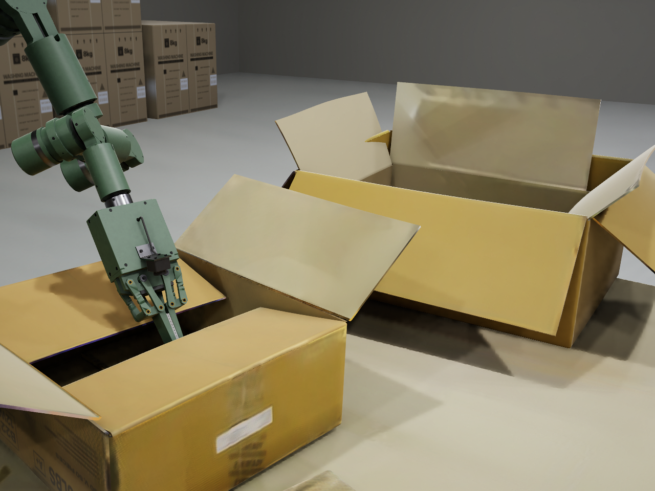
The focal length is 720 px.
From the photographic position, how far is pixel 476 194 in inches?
65.66

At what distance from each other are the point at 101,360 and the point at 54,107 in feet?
1.54

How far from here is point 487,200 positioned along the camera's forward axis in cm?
165.8

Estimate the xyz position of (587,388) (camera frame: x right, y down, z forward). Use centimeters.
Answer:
(40.5, 22.3, 112.2)

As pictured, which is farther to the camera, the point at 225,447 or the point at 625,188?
the point at 625,188

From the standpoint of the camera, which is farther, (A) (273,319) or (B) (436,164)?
(B) (436,164)

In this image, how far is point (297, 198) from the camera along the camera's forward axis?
117.2cm

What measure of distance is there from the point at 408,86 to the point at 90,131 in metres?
0.93

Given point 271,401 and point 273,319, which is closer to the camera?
point 271,401

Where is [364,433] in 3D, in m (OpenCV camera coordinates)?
(0.051, 0.262, 1.000)

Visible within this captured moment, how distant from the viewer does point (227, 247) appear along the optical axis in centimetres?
115.7

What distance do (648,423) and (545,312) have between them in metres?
0.21

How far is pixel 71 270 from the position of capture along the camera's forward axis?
110.4cm

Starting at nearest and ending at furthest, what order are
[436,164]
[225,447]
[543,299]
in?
[225,447] → [543,299] → [436,164]

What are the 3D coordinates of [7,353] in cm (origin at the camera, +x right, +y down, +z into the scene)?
(-36.9, 12.4, 83.3)

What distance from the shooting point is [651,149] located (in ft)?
4.36

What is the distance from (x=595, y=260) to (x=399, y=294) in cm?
35.6

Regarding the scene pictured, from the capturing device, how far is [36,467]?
0.87 m

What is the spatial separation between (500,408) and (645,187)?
1.930ft

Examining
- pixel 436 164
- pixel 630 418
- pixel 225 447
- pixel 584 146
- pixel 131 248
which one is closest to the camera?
pixel 225 447

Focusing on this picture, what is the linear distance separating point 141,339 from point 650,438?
79.2 cm

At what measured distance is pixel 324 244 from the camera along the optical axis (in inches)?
42.18

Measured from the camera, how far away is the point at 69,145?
100.3 cm
